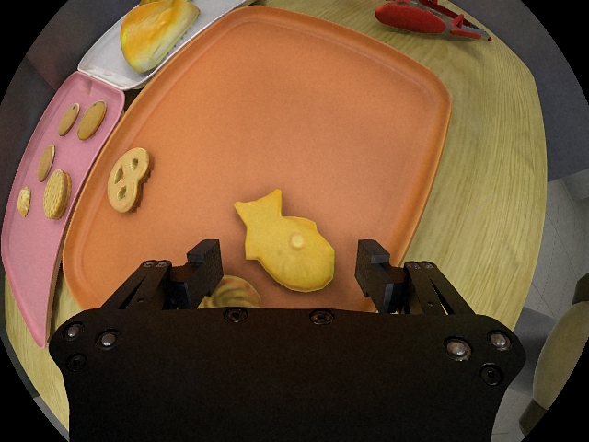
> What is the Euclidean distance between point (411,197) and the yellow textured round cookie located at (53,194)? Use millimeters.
Somewhere around 291 millimeters.
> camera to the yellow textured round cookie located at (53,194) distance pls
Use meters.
0.110 meters.
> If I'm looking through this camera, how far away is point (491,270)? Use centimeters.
Close to 12.0 centimeters.
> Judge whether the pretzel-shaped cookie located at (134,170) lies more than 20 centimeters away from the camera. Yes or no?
No
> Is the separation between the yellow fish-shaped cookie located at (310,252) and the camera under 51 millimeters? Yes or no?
No
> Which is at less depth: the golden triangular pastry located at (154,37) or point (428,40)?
The golden triangular pastry located at (154,37), by the look of it.
